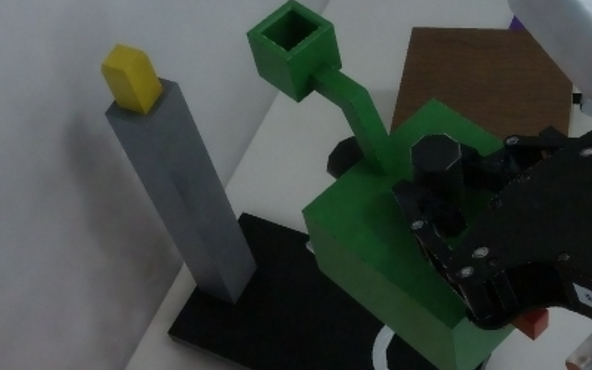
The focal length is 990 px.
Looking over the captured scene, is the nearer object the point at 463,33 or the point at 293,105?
the point at 463,33

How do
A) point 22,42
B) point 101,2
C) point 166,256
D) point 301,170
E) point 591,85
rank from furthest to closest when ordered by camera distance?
point 301,170, point 166,256, point 101,2, point 22,42, point 591,85

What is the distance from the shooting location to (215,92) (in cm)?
68.8

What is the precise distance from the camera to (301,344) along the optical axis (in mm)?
633

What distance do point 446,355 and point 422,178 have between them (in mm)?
77

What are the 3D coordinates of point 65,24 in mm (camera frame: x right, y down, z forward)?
(-122, -85, 521)

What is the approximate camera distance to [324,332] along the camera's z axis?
63.5 centimetres

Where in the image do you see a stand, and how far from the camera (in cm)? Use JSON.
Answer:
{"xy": [236, 304], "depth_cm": 66.0}

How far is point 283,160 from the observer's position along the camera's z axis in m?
0.74

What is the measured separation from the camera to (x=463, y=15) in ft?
2.59

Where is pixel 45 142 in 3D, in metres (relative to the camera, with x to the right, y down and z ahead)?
(-0.135, -0.023, 0.529)

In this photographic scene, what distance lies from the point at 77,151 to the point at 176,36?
112mm

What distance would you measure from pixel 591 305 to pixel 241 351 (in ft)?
1.10

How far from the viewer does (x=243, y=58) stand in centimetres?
71.4

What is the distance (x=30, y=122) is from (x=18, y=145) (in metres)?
0.01

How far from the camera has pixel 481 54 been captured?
2.205 feet

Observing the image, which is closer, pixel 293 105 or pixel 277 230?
pixel 277 230

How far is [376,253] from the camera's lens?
42.2cm
